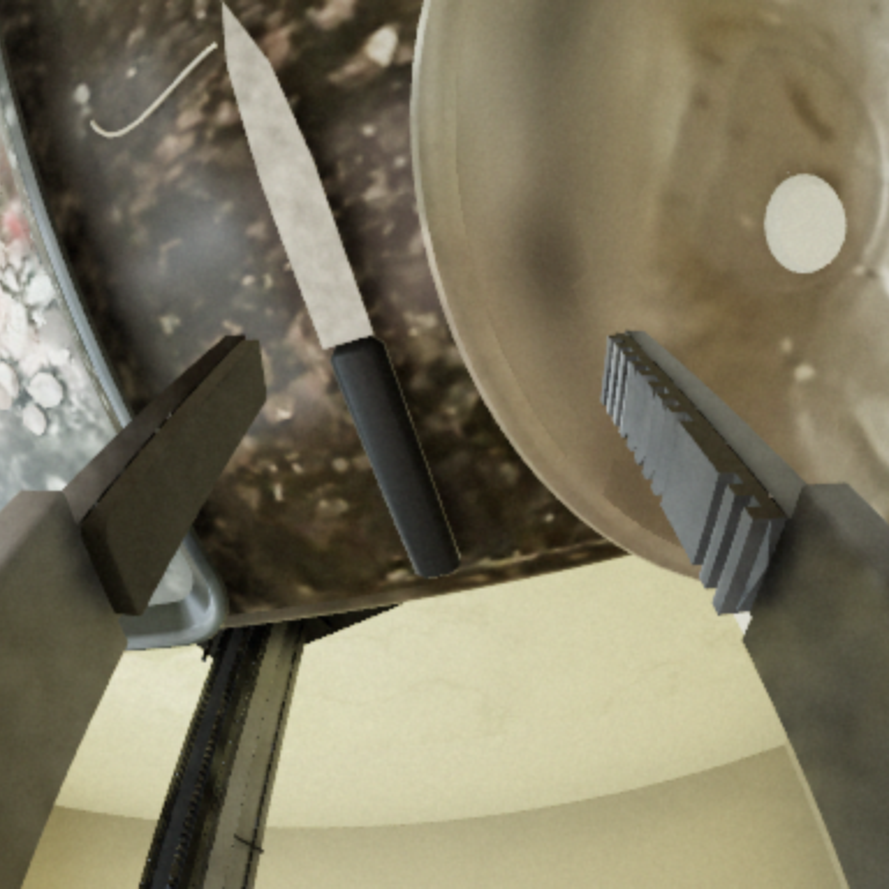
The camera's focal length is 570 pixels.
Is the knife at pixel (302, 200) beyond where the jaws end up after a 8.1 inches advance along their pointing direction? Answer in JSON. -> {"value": false}
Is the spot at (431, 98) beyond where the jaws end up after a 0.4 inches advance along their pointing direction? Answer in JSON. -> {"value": true}
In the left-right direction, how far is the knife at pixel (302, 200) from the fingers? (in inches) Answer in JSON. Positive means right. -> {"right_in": -1.6}
